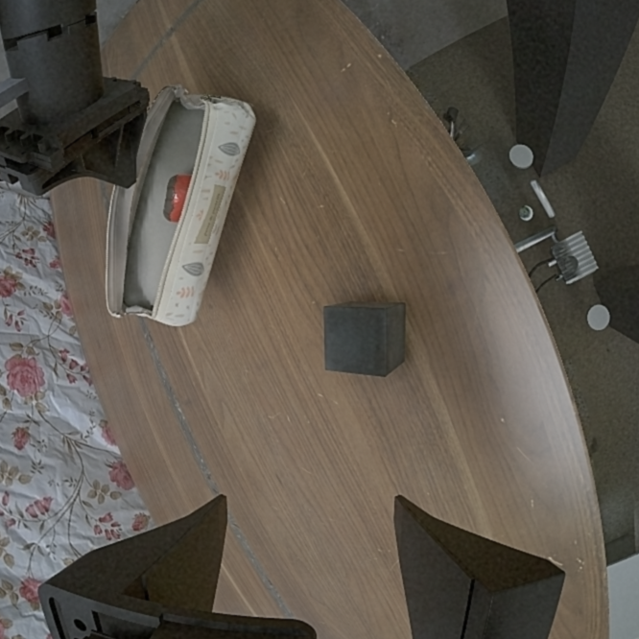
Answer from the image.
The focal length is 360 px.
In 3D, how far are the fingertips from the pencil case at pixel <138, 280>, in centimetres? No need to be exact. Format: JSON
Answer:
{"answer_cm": 28}
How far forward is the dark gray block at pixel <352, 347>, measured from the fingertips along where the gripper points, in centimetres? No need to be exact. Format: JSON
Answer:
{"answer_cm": 14}
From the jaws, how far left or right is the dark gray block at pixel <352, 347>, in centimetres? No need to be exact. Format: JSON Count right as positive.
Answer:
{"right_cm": 3}
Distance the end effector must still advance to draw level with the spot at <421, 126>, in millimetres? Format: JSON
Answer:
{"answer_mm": 104}
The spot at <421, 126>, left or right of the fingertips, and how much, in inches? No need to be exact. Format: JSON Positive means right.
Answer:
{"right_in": 4}
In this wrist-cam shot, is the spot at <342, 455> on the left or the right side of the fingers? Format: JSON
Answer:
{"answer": "right"}
